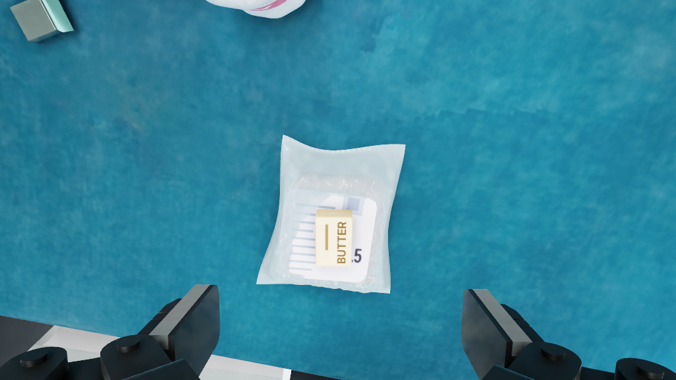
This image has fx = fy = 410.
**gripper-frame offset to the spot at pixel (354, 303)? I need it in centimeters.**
right by 1.0, down by 9.2 and forward by 20.2

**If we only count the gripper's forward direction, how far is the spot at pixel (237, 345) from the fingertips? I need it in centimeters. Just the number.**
21.1

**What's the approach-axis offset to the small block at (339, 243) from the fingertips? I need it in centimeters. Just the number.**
13.7

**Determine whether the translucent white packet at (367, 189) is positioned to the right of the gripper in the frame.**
Yes.

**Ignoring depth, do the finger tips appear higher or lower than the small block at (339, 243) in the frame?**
Lower.

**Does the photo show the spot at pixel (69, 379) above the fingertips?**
No.

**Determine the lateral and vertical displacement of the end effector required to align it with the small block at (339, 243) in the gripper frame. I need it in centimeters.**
left by 0.2 and down by 1.8

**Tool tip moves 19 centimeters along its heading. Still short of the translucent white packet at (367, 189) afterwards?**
No.

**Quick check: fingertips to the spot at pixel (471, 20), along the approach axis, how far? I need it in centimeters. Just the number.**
16.0

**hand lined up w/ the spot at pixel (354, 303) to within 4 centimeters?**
No.

